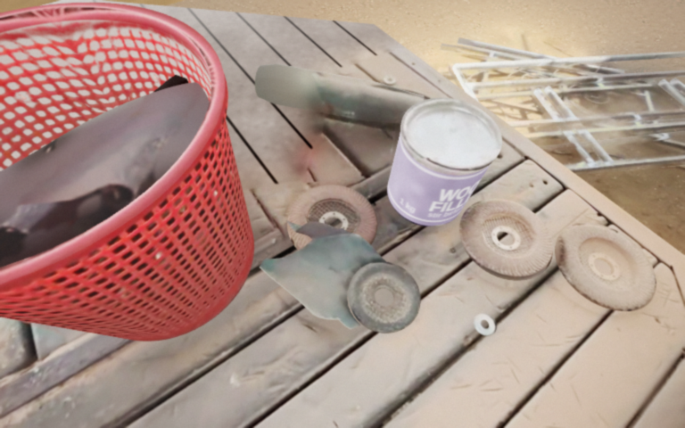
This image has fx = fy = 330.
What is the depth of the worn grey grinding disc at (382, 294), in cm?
37.0
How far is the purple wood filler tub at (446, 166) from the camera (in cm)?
37.7
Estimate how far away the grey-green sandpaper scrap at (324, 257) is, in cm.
38.0
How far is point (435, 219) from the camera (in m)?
0.418
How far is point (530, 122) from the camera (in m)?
1.425
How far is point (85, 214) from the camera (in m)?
0.197
